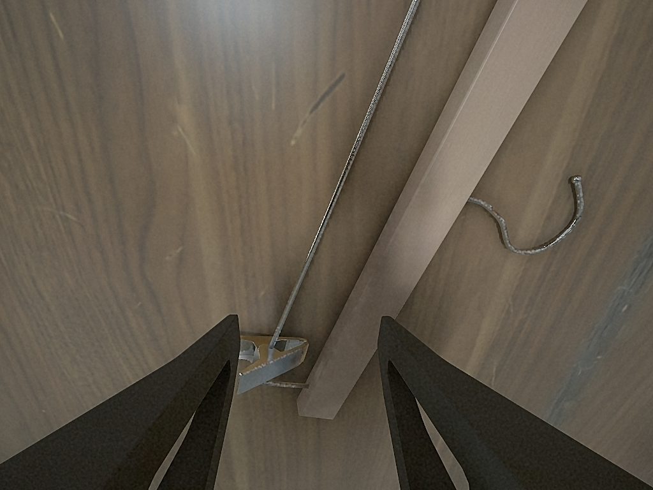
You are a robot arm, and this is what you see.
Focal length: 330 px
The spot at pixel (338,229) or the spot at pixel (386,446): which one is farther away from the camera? The spot at pixel (386,446)
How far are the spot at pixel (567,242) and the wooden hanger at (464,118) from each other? Approx. 10.8cm
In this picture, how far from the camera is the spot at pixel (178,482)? Approx. 8.2cm
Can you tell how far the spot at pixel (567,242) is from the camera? Approx. 18.9cm
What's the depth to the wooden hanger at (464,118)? Approx. 14.0cm
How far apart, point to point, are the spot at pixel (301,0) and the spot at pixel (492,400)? Approx. 14.8cm
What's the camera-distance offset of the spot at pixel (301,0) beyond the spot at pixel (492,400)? Approx. 6.5cm
